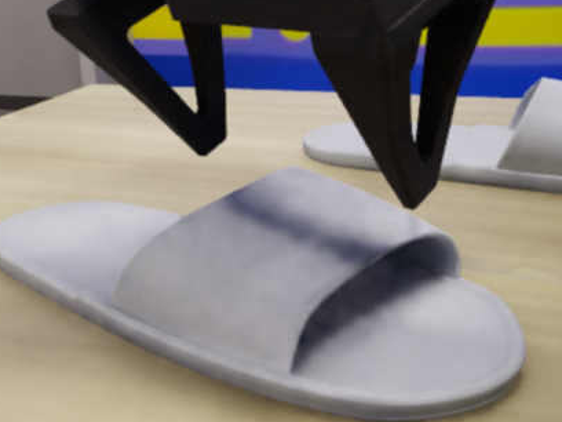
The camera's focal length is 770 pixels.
Question: distance from camera to the light grey blue slipper @ (420, 334) (centimeters)?
Answer: About 27.4 centimetres

Question: Need depth of the spot at (441, 236) from the camera. I need it in centimeters.
Answer: About 29.5 centimetres

Question: Tell me the distance from the viewpoint to the spot at (434, 82). I need it in centimeters.
Answer: About 22.6 centimetres

Question: what is distance of the spot at (73, 237) to the camera
I need it in centimeters.
Answer: About 35.9 centimetres

Question: Between the spot at (94, 196) and the spot at (28, 153), which is at greater depth?
Answer: The spot at (28, 153)

Question: What depth would a depth sensor at the camera report for the spot at (145, 181) (centimeters)?
Answer: About 47.6 centimetres

